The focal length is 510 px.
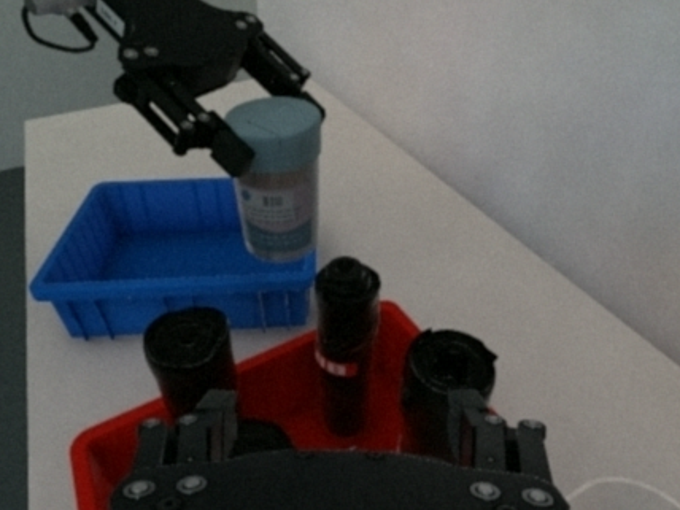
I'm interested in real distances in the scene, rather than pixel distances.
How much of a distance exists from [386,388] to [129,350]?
0.235 meters

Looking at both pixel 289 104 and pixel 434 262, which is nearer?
pixel 289 104

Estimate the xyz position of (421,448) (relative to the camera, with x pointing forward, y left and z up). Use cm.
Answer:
(27.6, -4.3, -9.9)

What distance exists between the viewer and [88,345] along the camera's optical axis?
48.5 centimetres

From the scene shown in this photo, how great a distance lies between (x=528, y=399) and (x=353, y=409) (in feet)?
0.508

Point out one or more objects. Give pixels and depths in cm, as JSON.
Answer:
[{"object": "blue-lidded container", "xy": [289, 197], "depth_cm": 26.1}]

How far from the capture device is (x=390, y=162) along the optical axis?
734 mm

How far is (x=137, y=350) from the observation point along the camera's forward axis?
48.0cm

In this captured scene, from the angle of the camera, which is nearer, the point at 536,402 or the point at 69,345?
the point at 536,402

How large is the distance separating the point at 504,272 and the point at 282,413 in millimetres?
280

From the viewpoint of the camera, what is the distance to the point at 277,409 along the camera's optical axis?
0.411 m

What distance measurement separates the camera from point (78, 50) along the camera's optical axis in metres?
0.298

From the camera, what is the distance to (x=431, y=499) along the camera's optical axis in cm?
10.6

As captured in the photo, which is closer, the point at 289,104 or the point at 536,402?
the point at 289,104

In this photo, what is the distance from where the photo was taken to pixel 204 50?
0.253m

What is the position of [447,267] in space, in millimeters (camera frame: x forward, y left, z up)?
(559, -117, -13)

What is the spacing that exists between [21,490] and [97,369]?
3.018 ft

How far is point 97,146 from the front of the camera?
2.569ft
